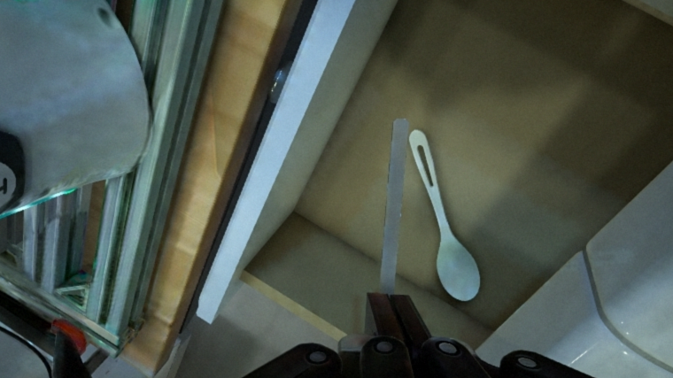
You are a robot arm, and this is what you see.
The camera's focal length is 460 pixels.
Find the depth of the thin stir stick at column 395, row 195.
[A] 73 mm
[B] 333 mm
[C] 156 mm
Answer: [C]
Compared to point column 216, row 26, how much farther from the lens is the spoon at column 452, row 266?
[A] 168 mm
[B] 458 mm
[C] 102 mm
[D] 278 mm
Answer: [C]
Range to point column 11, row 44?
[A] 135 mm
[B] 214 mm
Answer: [B]
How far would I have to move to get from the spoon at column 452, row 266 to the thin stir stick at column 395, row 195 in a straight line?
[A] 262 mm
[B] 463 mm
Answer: [A]
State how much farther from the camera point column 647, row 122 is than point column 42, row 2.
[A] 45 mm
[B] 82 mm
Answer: [B]
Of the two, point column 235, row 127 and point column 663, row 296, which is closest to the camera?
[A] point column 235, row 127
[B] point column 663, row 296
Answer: [B]
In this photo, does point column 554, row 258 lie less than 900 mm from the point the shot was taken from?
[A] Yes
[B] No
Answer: [A]
